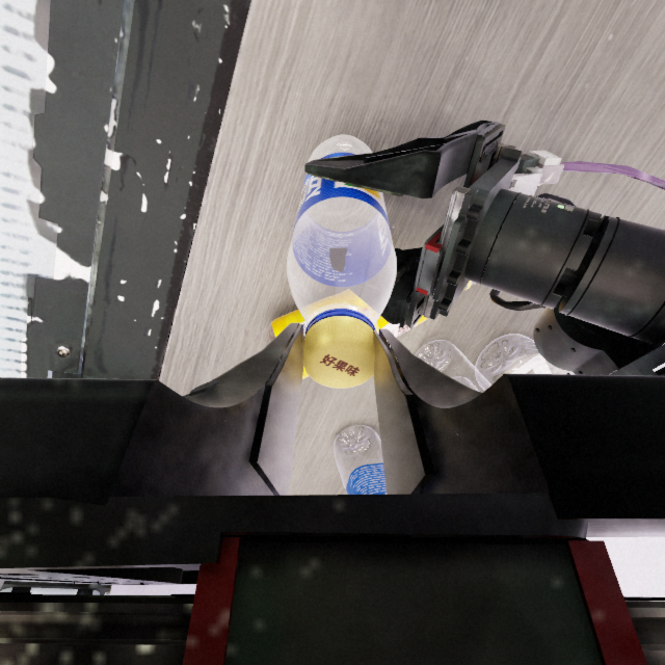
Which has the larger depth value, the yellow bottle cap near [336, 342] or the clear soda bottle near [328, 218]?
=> the clear soda bottle
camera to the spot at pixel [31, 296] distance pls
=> ~0.310 meters
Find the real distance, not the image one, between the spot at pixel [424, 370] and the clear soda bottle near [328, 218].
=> ~0.107 meters
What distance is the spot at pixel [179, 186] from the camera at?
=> ~0.297 meters
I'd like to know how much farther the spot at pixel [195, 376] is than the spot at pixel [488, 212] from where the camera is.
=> ~0.191 meters
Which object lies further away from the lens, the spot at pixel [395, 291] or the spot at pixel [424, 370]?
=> the spot at pixel [395, 291]
